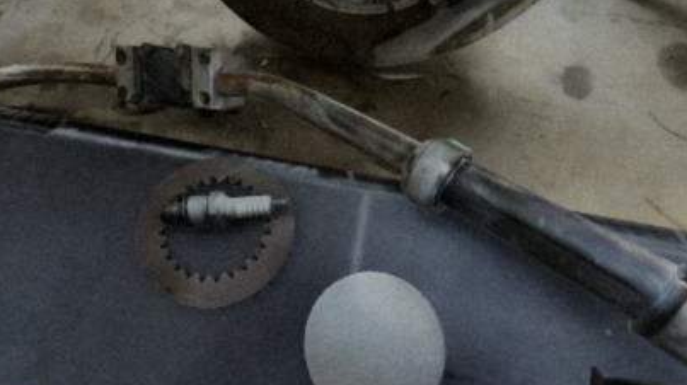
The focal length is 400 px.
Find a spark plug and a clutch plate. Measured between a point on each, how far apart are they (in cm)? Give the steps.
Spark plug: pixel (220, 215), depth ≈ 23.5 cm
Clutch plate: pixel (186, 292), depth ≈ 23.0 cm
Difference in the image plane ≈ 4.7 cm
Depth difference = 23.5 - 23.0 = 0.5 cm
Straight-line distance = √(difference in the image plane² + depth difference²) = √(4.7² + 0.5²) = 4.7 cm
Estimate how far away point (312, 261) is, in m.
0.239
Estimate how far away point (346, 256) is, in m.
0.240
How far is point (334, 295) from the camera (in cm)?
17.0
